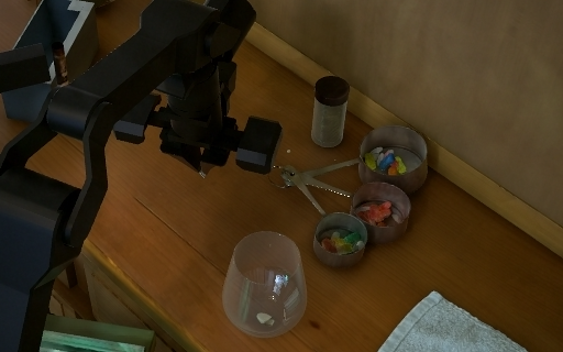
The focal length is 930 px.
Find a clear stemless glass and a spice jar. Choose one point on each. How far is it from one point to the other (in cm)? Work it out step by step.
Clear stemless glass: pixel (269, 294), depth ≈ 92.6 cm
Spice jar: pixel (334, 120), depth ≈ 116.5 cm
Gap across the image ≈ 20.3 cm
Depth gap = 116.5 - 92.6 = 23.9 cm
Distance = sqrt(gap across the image^2 + depth gap^2) = sqrt(20.3^2 + 23.9^2) = 31.4 cm
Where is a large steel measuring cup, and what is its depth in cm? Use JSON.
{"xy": [392, 134], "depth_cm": 118.1}
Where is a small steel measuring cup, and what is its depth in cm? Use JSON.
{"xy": [322, 227], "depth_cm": 109.7}
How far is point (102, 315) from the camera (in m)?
1.27
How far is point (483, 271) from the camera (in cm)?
107.8
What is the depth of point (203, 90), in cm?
95.0
